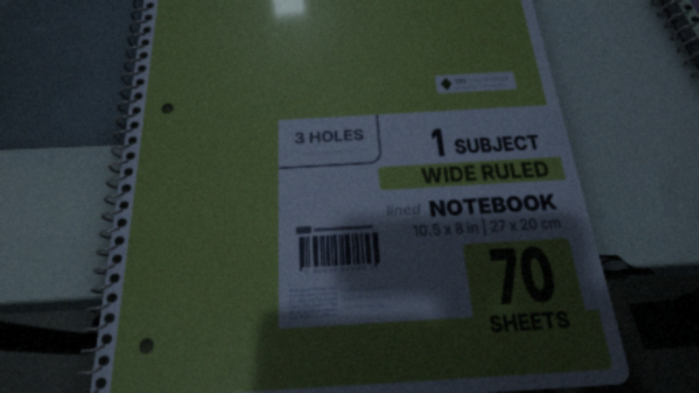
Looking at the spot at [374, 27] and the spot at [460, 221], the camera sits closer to the spot at [460, 221].
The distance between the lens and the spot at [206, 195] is 8 in.
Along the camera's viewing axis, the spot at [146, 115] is 8 in out.
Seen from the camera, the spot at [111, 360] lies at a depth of 7 in.
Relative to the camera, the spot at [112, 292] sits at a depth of 7 in.
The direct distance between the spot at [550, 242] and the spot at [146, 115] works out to 7 in.
